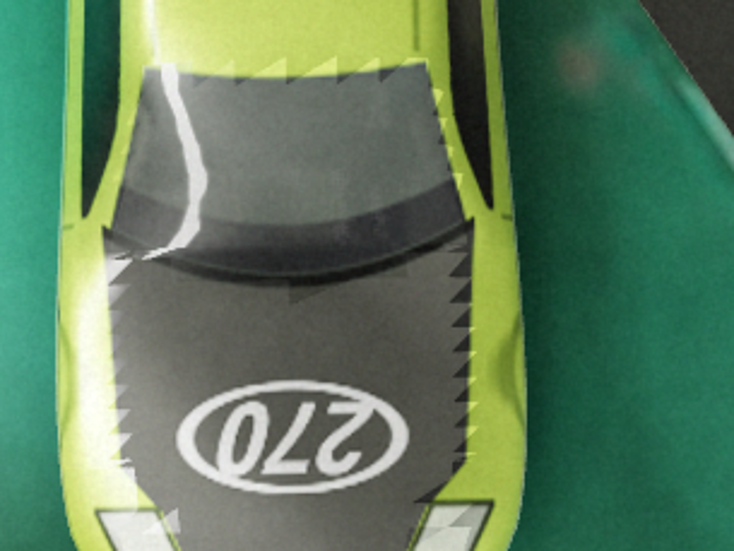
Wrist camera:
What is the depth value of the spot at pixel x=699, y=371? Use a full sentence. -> The distance from the camera to the spot at pixel x=699, y=371 comes out to 6.5in.
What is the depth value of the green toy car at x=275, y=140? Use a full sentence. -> The distance from the camera to the green toy car at x=275, y=140 comes out to 5.1in.
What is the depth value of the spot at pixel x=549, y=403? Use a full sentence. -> The distance from the camera to the spot at pixel x=549, y=403 comes out to 6.4in.
